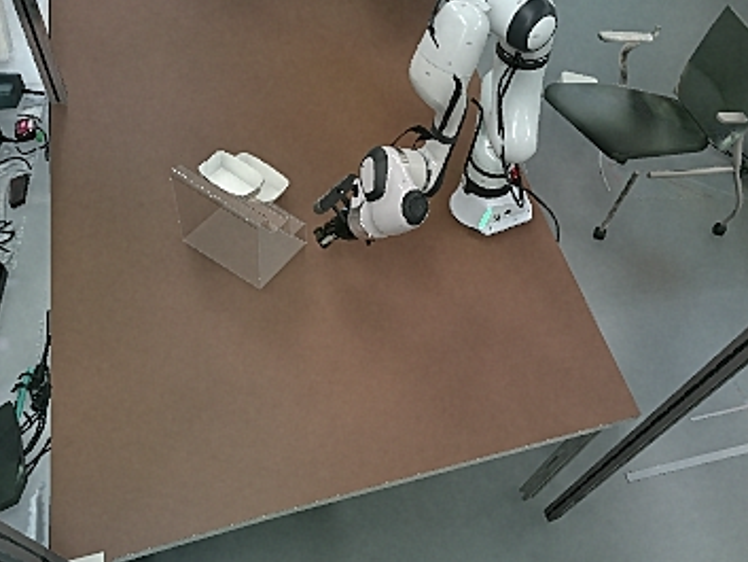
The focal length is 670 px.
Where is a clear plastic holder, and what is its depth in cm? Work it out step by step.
Pixel: (225, 227)
Edge pixels: (171, 185), (290, 260)
Apparent span = √((290 - 171)² + (260 - 185)²) = 141 px
Real span ≈ 31.3 cm
Distance = focal length × real span / apparent span = 670 × 31.3 / 141 = 148.7 cm
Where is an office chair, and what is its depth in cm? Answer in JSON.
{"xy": [729, 79], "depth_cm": 249.2}
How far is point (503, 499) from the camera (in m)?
2.127
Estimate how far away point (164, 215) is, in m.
1.599
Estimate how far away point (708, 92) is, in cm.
257.3
